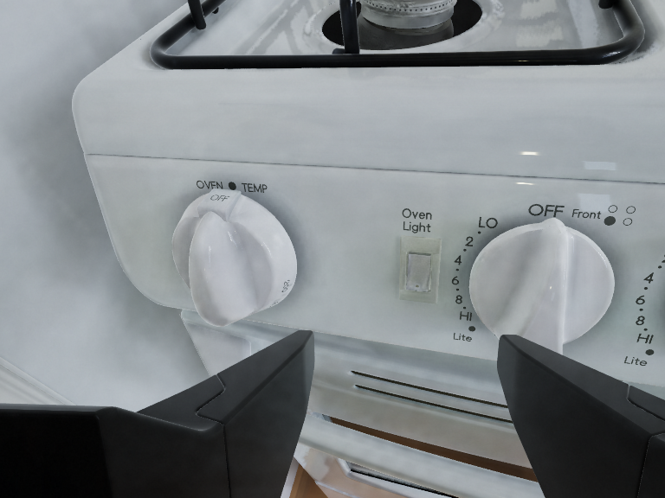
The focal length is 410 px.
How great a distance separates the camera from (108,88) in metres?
0.20

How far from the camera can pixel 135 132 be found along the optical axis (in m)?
0.19

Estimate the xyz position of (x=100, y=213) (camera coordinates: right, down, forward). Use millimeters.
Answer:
(-183, -28, 339)

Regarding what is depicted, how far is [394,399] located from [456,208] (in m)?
0.15

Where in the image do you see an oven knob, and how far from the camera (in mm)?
(250, 270), 180 mm

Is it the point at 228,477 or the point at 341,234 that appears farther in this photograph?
the point at 341,234

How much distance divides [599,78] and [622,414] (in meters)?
0.12

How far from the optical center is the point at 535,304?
0.13 m

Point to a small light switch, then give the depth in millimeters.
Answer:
[416,262], 172 millimeters

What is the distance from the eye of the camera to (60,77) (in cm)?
29.4

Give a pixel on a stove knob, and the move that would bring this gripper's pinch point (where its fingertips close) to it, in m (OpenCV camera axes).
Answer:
[570,287], offset (0.066, -0.014, 0.034)

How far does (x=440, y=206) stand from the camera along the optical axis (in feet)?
0.53

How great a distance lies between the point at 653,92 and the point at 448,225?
0.08 m

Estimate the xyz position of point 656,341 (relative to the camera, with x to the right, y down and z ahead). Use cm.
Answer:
(13.2, 3.8, 15.7)

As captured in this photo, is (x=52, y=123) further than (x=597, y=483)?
Yes

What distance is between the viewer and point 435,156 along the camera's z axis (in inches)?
6.05

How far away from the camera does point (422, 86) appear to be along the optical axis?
0.498ft

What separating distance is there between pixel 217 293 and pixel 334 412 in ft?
0.63

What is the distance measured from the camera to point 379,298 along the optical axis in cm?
19.0

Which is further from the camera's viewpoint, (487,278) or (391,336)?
(391,336)
